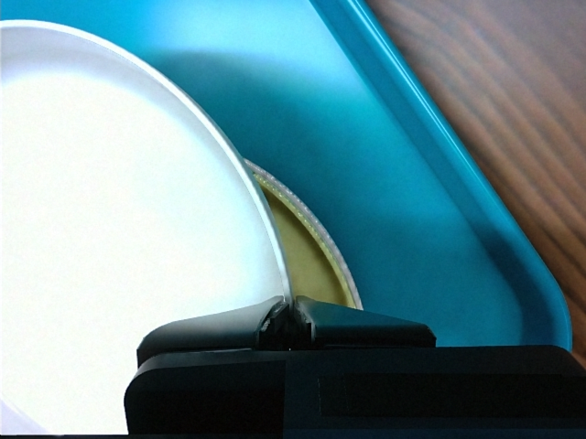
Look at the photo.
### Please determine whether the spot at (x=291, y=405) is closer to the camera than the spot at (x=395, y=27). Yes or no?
Yes.

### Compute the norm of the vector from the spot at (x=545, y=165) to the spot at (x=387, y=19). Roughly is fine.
Estimated: 8 cm.

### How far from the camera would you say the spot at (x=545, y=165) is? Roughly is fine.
19 cm from the camera.

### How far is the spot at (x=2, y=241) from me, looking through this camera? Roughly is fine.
Approximately 21 cm.

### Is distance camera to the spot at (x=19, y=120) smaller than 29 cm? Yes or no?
Yes.

